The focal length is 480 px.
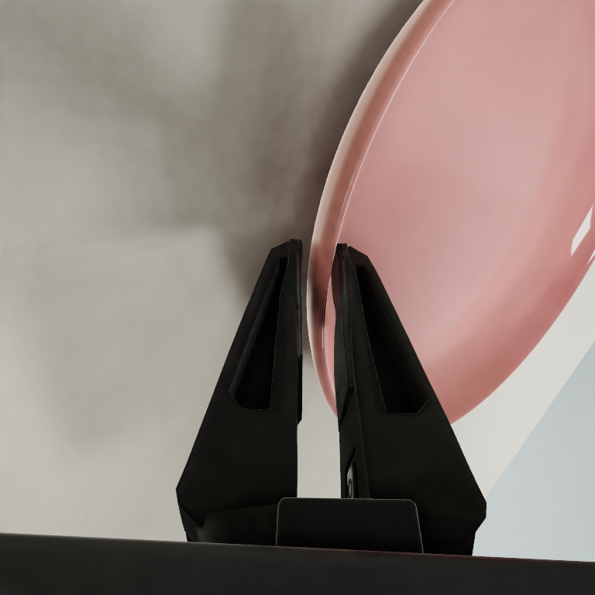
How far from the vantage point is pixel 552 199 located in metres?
0.20

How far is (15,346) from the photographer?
0.10 meters

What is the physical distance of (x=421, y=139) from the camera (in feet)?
0.43

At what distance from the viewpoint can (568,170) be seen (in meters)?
0.20

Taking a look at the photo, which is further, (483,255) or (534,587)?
(483,255)

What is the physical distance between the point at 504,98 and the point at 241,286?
10.0cm

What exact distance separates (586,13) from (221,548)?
18.5 centimetres

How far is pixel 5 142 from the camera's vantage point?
0.285 feet

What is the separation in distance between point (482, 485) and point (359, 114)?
14.85 inches

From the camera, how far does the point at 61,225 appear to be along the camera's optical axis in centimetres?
9.9

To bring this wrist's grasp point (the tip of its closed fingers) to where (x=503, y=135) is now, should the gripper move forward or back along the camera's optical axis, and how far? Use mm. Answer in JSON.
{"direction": "forward", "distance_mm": 34}

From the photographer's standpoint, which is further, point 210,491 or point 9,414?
point 9,414

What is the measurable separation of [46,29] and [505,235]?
165 mm

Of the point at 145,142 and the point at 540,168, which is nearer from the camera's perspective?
the point at 145,142

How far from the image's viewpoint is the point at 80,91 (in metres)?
0.09

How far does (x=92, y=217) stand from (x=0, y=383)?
43mm

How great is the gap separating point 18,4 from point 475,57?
110 mm

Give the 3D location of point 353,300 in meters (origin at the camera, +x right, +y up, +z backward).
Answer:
(0.012, -0.001, -0.101)

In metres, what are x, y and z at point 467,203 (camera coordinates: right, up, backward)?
(0.057, 0.032, -0.160)

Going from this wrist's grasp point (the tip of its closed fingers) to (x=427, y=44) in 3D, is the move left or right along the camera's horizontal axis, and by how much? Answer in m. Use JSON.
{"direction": "right", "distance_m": 0.026}

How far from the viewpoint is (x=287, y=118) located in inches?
4.79

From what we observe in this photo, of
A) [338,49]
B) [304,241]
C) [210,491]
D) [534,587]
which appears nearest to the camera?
[534,587]

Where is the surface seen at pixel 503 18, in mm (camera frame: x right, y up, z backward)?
(57, 77, -131)

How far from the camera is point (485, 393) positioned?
0.678 ft

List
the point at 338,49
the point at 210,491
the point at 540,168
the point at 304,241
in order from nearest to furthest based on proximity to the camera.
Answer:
the point at 210,491 → the point at 338,49 → the point at 304,241 → the point at 540,168

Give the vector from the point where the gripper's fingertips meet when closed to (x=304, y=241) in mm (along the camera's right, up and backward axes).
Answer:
(-3, 8, -24)

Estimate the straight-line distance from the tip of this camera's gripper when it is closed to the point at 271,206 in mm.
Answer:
23
